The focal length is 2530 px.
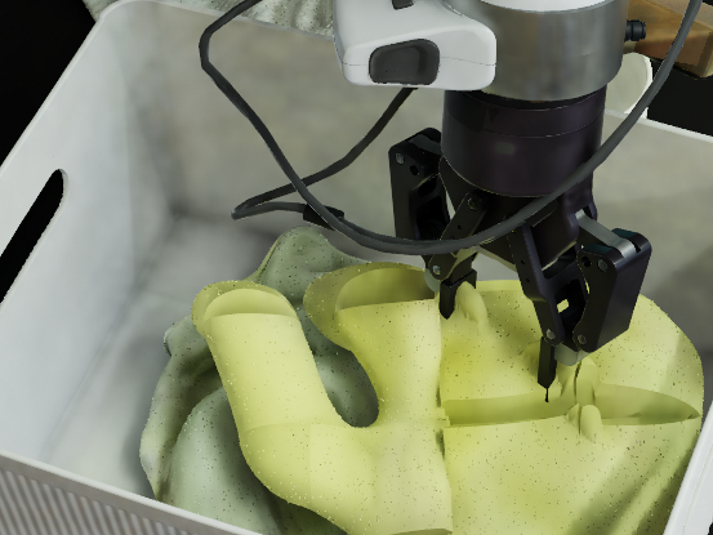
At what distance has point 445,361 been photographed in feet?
4.066

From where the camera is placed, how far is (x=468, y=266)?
124.5 centimetres

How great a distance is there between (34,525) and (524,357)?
24.9cm

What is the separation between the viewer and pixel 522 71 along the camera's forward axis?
110.1cm

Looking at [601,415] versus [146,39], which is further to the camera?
[146,39]

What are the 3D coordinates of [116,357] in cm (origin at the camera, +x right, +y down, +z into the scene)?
(-13.2, 5.0, 139.5)

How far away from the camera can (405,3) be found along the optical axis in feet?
3.663

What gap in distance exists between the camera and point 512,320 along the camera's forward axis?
124.9 centimetres

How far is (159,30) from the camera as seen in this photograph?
53.16 inches

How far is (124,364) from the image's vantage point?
1.392m

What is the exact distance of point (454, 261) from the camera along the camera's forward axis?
48.14 inches

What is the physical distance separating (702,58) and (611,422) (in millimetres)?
187

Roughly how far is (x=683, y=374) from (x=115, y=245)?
1.106ft

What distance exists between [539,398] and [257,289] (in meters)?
0.158

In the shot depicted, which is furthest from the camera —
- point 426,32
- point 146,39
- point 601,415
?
point 146,39

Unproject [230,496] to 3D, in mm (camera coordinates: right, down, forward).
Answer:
(-64, 116, 1282)

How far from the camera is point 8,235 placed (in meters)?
1.284

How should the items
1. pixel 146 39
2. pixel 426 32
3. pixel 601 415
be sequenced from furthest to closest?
pixel 146 39 > pixel 601 415 > pixel 426 32

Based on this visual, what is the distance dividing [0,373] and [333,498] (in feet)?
0.640

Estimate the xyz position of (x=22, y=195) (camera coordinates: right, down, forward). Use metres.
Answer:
(-0.169, -0.037, 1.289)

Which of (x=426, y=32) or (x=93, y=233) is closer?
(x=426, y=32)

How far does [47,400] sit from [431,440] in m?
0.234
